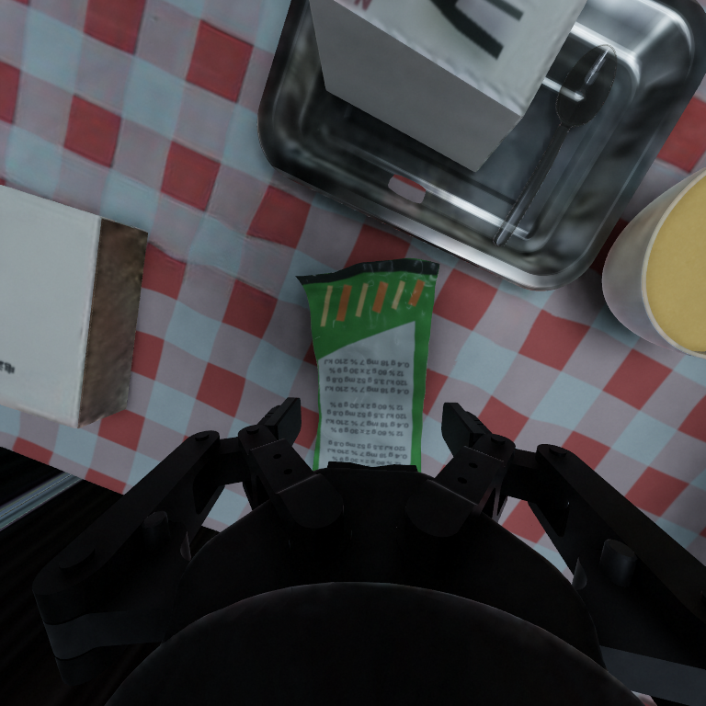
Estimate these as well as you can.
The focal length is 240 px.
Q1. If I'm looking through this camera, how far away is point x=523, y=51?
[1] 4.6 inches
[2] 2.2 inches
A1. 1

Q2. What's the as-the-crow-flies distance from the green snack bag at x=347, y=312 to the transparent spoon at x=588, y=69?
[1] 16.4 inches
[2] 8.8 inches
A2. 2

Q3. Can you measure point x=525, y=21 to point x=88, y=268?
[1] 5.4 inches
[2] 11.5 inches
A3. 2

Q4. between point x=525, y=21 and the transparent spoon at x=588, y=69 which is further from camera
[1] the transparent spoon at x=588, y=69
[2] point x=525, y=21
A4. 1

